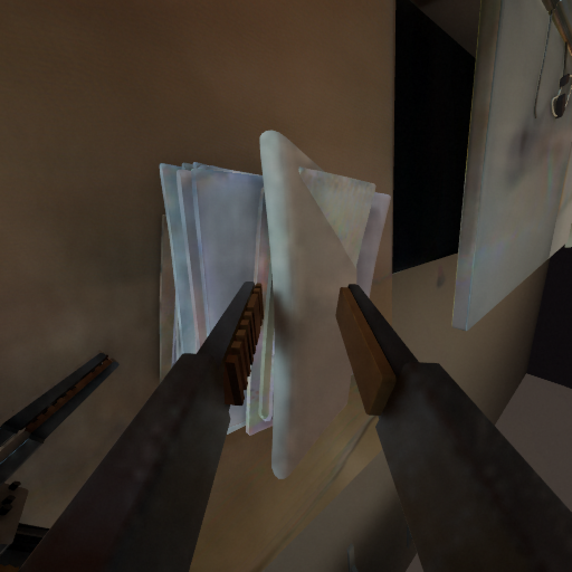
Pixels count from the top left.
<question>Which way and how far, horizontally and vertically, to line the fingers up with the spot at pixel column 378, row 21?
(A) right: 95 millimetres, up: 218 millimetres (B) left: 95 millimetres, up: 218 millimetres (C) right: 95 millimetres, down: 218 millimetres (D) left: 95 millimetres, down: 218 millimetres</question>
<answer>A</answer>
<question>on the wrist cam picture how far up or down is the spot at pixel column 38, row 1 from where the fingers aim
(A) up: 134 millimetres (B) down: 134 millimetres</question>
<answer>A</answer>
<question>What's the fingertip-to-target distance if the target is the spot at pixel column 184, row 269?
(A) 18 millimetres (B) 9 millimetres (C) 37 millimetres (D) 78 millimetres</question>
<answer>D</answer>
